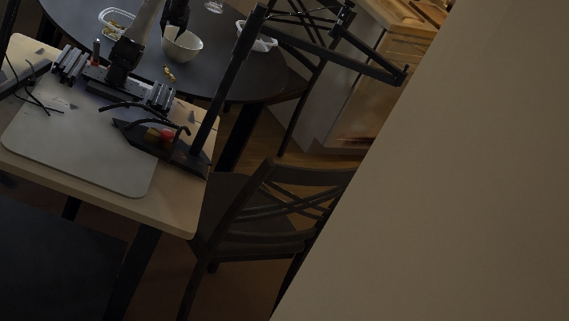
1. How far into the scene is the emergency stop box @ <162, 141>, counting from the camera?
Close to 2.36 meters.
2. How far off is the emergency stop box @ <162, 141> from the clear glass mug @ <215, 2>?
Around 1.35 meters.
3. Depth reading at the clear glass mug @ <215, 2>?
I'd say 3.56 meters.
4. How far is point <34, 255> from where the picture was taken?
That's 2.56 meters.
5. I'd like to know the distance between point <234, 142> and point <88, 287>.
roughly 1.06 meters
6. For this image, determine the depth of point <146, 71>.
Close to 2.86 meters.
